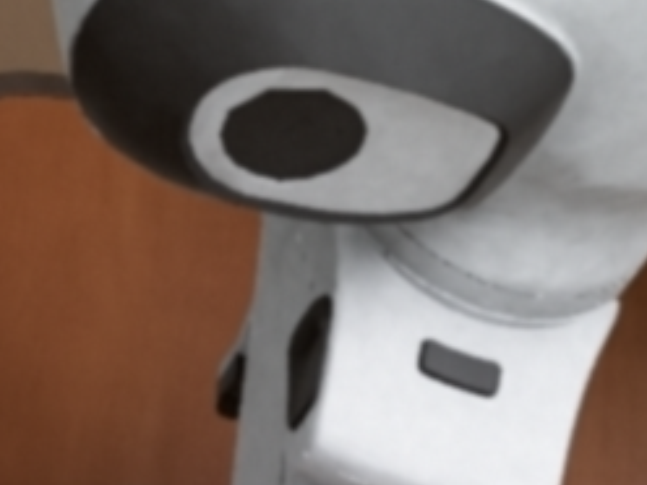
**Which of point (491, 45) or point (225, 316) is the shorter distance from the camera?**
Should be point (491, 45).

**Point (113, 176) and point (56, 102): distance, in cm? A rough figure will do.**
~4 centimeters

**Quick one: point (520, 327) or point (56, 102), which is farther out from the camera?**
Looks like point (56, 102).

